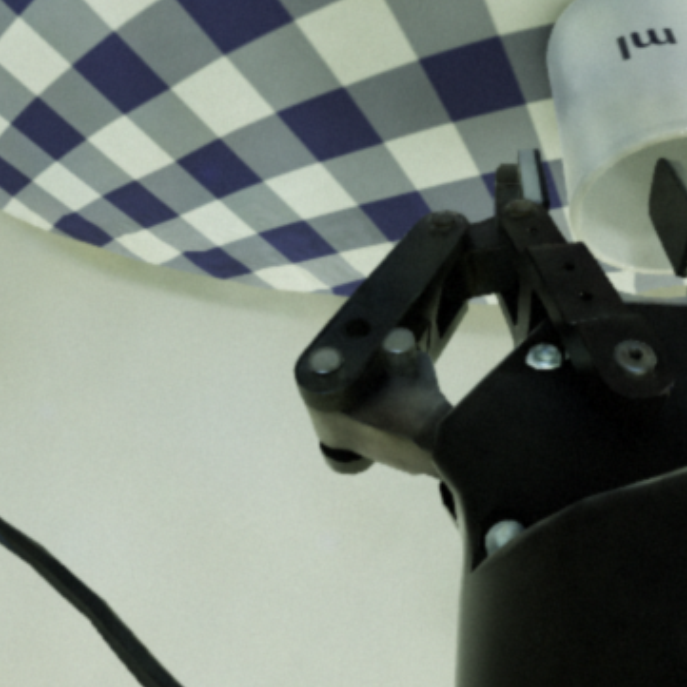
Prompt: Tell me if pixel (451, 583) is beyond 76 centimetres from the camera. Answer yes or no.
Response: no

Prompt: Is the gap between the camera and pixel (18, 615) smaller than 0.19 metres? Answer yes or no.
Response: no

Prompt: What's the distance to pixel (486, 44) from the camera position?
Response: 19.7 centimetres

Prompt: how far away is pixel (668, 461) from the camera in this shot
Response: 6.1 centimetres

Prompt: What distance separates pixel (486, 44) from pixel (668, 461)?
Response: 20.3 centimetres

